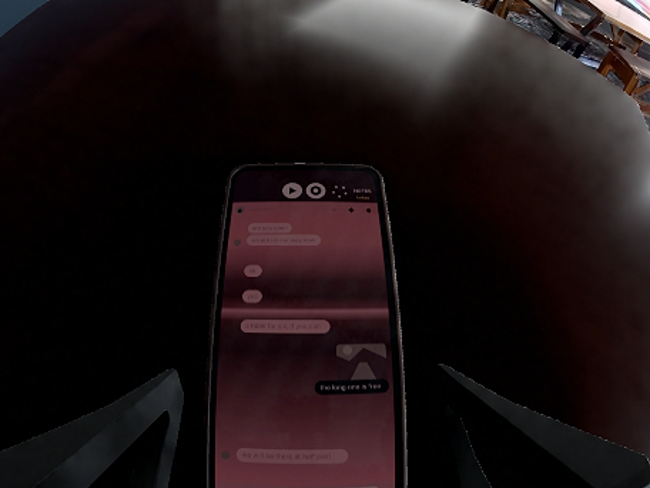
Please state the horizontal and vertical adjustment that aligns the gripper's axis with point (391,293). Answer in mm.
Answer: Move 35 mm right and 16 mm up.
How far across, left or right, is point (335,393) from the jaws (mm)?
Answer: About 11 mm right.
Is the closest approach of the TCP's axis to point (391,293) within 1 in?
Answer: no
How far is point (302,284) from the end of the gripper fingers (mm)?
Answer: 43 mm away.
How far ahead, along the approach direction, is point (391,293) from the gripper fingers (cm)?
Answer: 3.6 cm from the fingertips.
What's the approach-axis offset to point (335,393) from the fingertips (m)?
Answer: Around 0.007 m forward.
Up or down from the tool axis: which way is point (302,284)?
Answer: Shift up.
